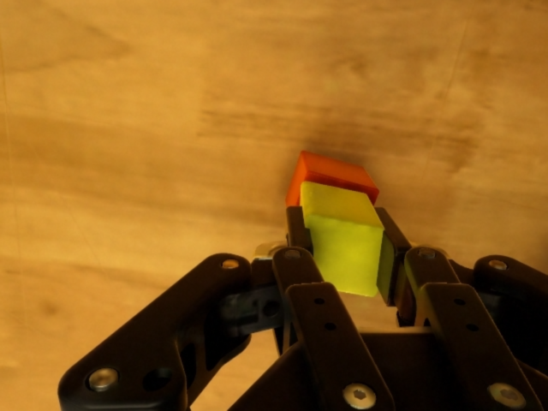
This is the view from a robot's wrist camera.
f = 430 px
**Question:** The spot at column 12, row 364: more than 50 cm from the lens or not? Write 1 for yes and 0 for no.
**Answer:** 0

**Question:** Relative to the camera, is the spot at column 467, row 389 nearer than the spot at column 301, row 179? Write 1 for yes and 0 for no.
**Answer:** 1

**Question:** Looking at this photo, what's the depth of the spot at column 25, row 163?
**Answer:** 21.0 cm.

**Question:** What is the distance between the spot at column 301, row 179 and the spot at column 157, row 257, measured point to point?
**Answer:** 9.5 cm.

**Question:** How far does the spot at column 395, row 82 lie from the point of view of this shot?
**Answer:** 19.9 cm.

